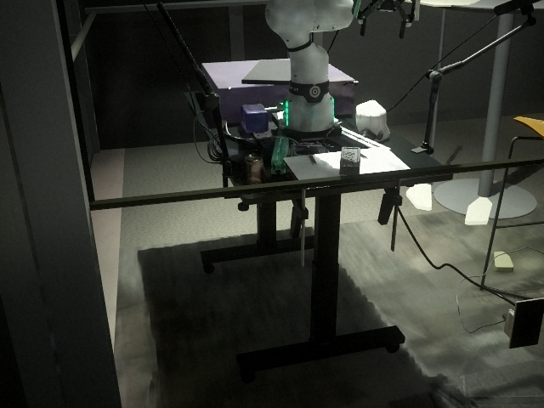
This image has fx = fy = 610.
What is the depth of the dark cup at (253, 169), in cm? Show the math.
True span ≈ 6.0 cm
Endpoints: (242, 169), (264, 169)
Apparent span = 264 - 242 = 22 px
Distance from the camera = focal length × true span / apparent span = 610 × 6.0 / 22 = 166.4 cm
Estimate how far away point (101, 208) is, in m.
1.198
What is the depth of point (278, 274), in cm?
265.3
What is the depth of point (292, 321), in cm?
233.2
